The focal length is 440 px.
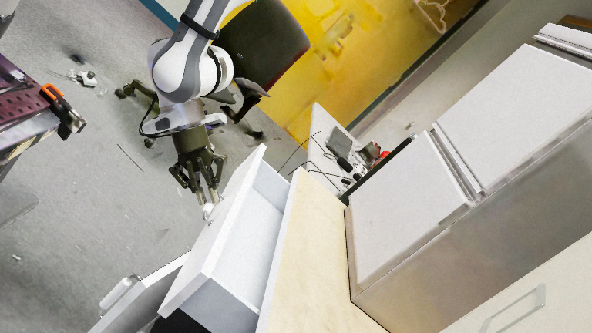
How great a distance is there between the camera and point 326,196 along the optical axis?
123.5 centimetres

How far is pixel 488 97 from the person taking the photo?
100.2 cm

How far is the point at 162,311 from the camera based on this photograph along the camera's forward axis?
2.422ft

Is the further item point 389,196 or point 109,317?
point 389,196

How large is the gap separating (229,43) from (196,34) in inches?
73.09

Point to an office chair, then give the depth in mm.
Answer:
[257, 72], 2604 mm

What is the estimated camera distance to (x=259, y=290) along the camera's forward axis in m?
0.95

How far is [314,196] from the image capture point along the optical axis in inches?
45.92

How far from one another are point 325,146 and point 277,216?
94.6 cm

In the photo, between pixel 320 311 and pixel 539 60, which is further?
pixel 539 60

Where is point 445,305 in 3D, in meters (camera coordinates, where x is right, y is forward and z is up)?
(0.304, 0.905, -0.283)

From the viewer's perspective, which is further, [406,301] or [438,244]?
[406,301]

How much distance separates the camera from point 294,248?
0.90 meters

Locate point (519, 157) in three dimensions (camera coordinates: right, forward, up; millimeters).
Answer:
(388, 772, 15)

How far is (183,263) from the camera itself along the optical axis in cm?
87.1

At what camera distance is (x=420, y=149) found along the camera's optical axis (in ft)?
3.58

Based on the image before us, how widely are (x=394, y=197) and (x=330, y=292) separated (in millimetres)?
279

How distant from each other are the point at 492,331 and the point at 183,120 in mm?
727
